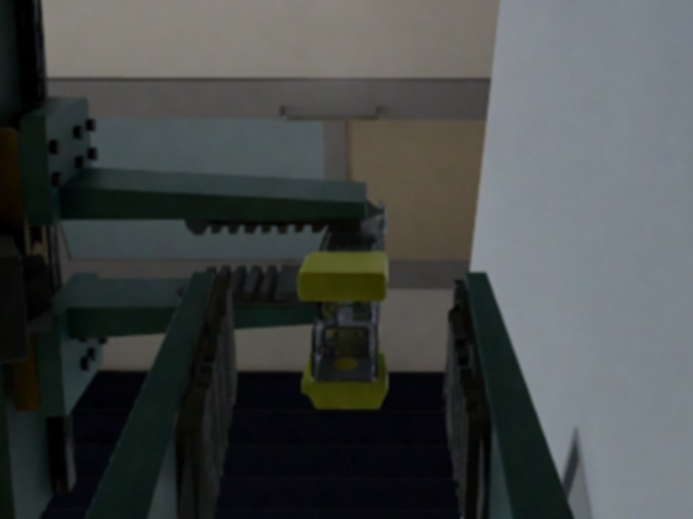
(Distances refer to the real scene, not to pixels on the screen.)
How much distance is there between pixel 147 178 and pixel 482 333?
4.89 inches

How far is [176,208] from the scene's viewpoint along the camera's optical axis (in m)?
0.252

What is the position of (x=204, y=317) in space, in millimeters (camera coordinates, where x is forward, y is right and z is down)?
(178, -25, 10)

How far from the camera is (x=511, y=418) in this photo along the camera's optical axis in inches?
5.96

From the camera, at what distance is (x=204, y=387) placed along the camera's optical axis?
0.159 metres

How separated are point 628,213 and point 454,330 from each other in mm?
582

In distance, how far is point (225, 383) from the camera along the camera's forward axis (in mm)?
183

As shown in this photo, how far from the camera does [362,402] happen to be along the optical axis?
0.214m

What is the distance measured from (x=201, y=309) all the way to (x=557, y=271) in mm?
851

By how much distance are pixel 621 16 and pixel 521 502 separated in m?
0.660

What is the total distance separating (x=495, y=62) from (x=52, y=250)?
1.251 meters

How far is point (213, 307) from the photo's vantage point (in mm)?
182

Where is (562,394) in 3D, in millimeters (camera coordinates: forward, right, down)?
(979, 206, 127)

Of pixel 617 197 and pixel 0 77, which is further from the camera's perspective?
pixel 617 197

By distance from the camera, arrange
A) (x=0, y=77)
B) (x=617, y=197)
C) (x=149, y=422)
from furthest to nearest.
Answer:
(x=617, y=197) → (x=0, y=77) → (x=149, y=422)

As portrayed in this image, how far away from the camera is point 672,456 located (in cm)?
63.1

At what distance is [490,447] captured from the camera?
15.3cm

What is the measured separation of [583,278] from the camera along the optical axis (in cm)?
87.7

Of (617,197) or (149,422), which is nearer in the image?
(149,422)

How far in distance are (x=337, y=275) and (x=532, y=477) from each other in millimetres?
75

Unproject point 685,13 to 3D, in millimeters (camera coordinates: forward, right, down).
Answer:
(587, 200, -145)

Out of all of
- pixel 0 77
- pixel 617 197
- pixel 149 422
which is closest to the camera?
pixel 149 422
